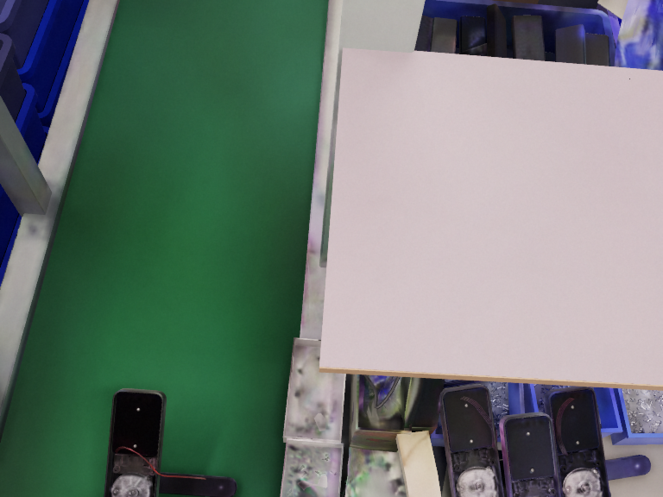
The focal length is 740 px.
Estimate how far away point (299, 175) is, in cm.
118.8
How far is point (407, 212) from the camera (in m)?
0.610
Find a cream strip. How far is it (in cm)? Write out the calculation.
Pixel: (416, 462)
Endpoints: (401, 468), (434, 462)
Span in pixels = sqrt((434 - 401)^2 + (468 - 462)^2) = 34 px
True span ≈ 4.2 cm
Depth = focal length * true span / span in pixels = 740 * 4.2 / 34 = 91.4 cm
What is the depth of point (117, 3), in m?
1.335
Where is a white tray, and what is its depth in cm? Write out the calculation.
Pixel: (325, 416)
Endpoints: (312, 440), (319, 340)
Span in pixels = sqrt((319 - 312)^2 + (440 - 340)^2) = 100 px
True span ≈ 13.4 cm
Depth = focal length * true span / span in pixels = 740 * 13.4 / 100 = 99.2 cm
